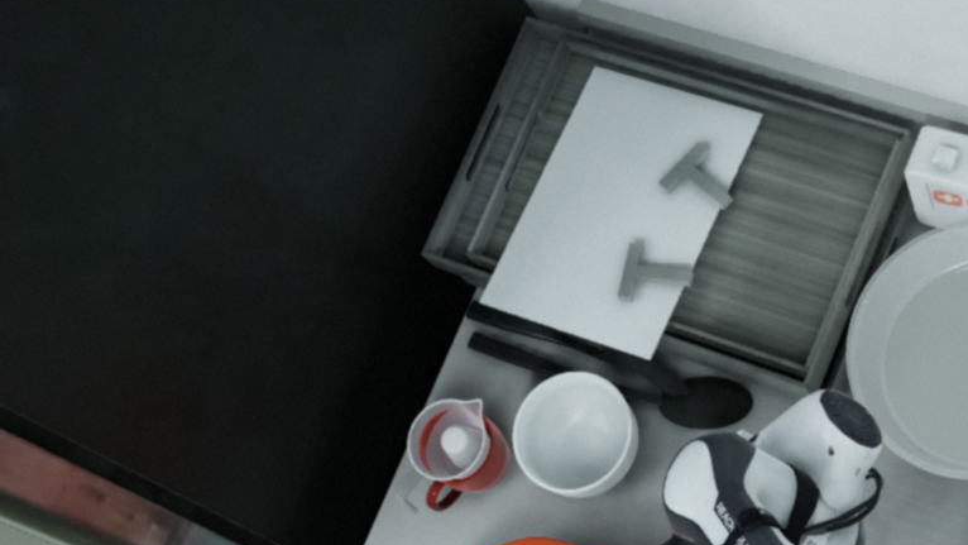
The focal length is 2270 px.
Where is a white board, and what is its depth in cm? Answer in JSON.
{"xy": [568, 204], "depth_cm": 242.2}
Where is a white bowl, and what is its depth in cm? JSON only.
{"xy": [583, 426], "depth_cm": 240.7}
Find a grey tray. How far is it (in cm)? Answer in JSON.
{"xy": [455, 233], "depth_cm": 248.0}
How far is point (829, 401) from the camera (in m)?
2.002
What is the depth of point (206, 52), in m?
2.014
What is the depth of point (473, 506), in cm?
242.3
